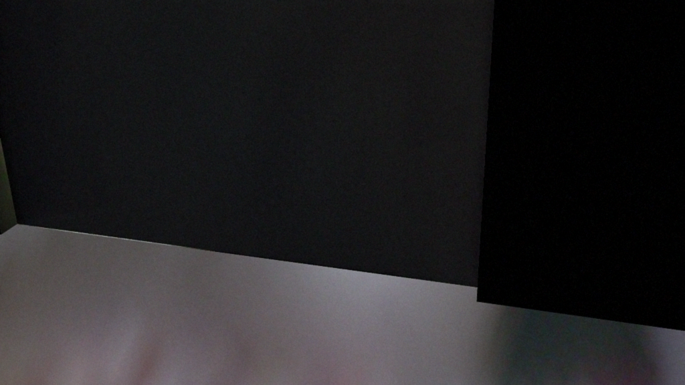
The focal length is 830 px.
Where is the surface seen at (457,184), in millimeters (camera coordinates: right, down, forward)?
(323, -22, 2313)

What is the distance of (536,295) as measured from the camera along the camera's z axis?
2284mm

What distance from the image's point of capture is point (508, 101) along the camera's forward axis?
2.093 metres

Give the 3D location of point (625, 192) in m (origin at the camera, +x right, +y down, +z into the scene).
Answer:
(0.717, -0.001, 2.096)

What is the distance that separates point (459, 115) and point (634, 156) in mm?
460

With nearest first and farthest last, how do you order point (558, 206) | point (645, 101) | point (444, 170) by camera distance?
point (645, 101)
point (558, 206)
point (444, 170)

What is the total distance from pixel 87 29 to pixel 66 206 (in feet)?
2.066

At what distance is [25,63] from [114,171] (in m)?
0.428

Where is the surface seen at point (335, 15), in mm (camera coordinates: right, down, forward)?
(-19, -477, 2219)

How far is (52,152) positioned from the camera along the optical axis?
2.686 metres

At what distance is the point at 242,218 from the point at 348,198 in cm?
36.2

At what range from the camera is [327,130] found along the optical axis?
7.756ft

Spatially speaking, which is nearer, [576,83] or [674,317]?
[576,83]

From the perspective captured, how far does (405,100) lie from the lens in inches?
88.91

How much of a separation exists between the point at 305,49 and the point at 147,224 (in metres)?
0.837

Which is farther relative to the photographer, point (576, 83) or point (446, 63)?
point (446, 63)

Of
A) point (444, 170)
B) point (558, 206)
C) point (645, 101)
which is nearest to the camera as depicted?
point (645, 101)

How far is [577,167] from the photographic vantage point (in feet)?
6.912

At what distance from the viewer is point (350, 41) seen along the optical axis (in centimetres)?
223.7

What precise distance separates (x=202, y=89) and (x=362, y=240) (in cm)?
65.3

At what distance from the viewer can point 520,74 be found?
2.057m

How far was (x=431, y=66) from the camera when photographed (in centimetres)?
219.8
